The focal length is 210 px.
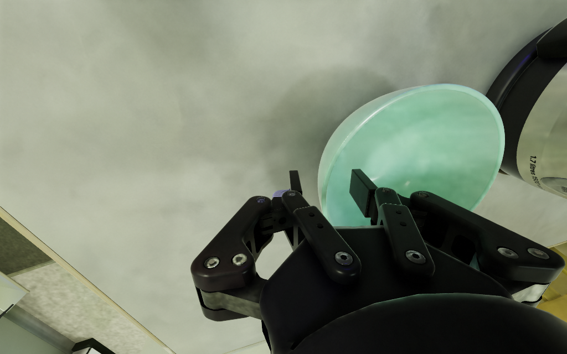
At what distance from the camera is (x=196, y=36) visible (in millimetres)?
162

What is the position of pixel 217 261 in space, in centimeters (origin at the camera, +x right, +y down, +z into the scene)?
(-2.5, 3.2, 7.8)

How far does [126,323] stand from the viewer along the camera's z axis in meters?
1.404

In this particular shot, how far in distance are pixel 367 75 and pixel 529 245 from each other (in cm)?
16.5

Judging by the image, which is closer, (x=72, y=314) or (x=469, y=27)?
(x=469, y=27)

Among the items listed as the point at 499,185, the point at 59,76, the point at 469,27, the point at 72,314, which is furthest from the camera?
the point at 72,314

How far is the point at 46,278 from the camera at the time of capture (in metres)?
1.153

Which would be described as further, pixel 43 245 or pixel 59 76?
pixel 43 245

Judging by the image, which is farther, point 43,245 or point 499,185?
point 499,185

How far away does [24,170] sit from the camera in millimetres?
187

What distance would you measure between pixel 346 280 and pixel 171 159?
0.633ft

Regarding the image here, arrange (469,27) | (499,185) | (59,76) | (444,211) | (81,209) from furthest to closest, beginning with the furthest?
(499,185), (81,209), (469,27), (59,76), (444,211)

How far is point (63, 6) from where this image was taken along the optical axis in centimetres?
14.4

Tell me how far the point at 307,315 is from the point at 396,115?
0.199 metres

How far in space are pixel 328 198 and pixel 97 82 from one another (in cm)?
22.0

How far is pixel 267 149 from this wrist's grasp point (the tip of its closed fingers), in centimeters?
7.0

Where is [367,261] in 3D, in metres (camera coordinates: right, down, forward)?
(0.032, 0.032, 0.079)

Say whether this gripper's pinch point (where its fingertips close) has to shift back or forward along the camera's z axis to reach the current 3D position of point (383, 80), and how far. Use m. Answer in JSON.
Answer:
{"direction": "forward", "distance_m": 0.024}

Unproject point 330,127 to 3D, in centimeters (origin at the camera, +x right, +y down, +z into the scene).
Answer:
(4.8, -5.0, 20.9)

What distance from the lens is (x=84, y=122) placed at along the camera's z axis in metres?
0.177

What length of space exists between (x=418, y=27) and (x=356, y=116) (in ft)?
0.378

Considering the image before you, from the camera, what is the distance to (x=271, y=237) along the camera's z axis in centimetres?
12.4

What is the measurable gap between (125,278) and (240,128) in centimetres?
24.1

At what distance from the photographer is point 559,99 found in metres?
0.163

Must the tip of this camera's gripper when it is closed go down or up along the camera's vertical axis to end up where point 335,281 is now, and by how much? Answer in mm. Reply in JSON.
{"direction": "down", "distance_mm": 33}

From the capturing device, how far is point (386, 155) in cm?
22.8

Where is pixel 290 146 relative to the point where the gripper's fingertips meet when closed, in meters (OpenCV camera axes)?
(-0.027, -0.034, 0.040)
